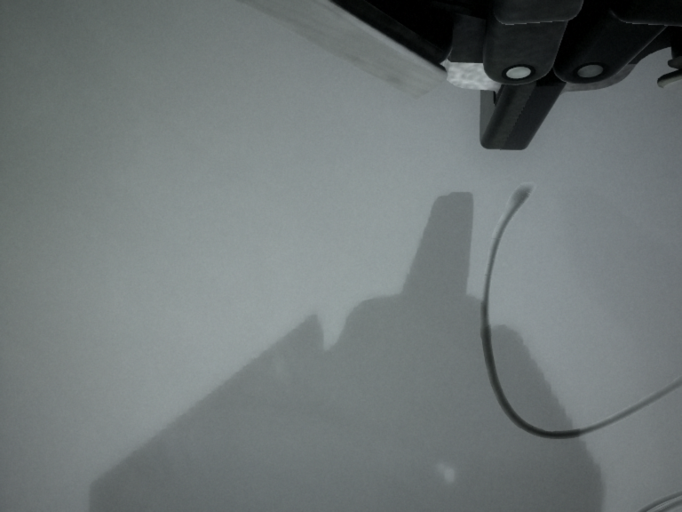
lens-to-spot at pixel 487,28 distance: 11.3 centimeters
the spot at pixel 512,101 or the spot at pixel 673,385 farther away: The spot at pixel 673,385
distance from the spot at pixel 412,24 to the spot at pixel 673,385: 13.6 centimeters
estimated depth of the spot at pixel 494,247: 19.4 centimeters
